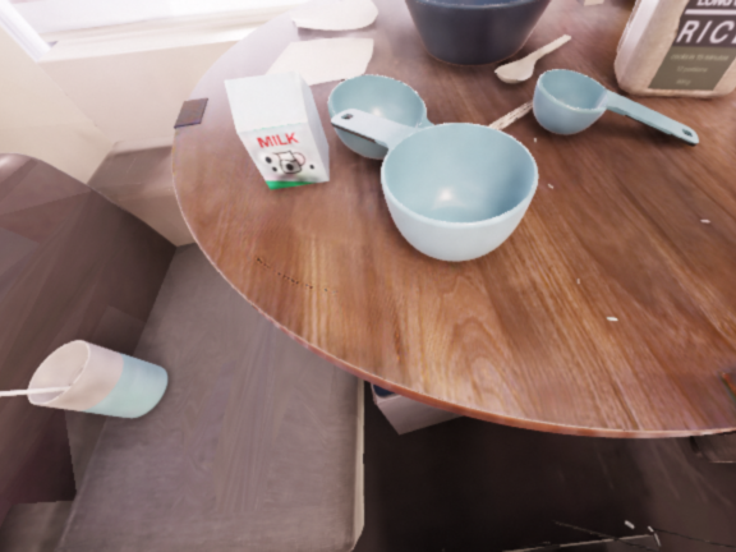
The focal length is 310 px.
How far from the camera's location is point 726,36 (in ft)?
0.711

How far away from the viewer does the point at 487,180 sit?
21.8 centimetres

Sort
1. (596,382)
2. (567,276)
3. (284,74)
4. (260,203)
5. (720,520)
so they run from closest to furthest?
(596,382) < (567,276) < (284,74) < (260,203) < (720,520)

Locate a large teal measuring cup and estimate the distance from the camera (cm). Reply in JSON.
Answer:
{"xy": [483, 173], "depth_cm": 21.7}

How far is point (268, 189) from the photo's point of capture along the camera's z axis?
28.4cm

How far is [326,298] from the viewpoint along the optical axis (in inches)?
8.41

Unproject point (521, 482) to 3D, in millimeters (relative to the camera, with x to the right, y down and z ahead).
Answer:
(512, 673, 959)

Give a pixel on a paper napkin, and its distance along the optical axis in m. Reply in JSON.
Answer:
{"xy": [357, 17], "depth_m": 0.451}

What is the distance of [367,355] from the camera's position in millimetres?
187

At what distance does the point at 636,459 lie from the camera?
917 millimetres

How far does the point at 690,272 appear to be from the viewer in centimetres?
17.3

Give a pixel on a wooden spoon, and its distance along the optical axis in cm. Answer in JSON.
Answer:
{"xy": [509, 70], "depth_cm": 32.6}

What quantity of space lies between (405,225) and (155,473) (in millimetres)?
960

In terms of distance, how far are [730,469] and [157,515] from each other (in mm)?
1624

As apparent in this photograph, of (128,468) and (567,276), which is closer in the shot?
(567,276)

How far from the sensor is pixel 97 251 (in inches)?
40.37

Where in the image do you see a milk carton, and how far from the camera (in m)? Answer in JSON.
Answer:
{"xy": [262, 116], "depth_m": 0.234}

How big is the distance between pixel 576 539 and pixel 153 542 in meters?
1.103

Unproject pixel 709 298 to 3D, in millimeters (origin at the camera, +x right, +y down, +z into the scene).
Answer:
(210, 14, 163)

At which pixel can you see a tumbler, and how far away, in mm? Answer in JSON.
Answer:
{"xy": [110, 372], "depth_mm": 823}

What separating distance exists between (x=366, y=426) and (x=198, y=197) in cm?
106.3

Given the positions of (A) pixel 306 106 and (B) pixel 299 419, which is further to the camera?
(B) pixel 299 419
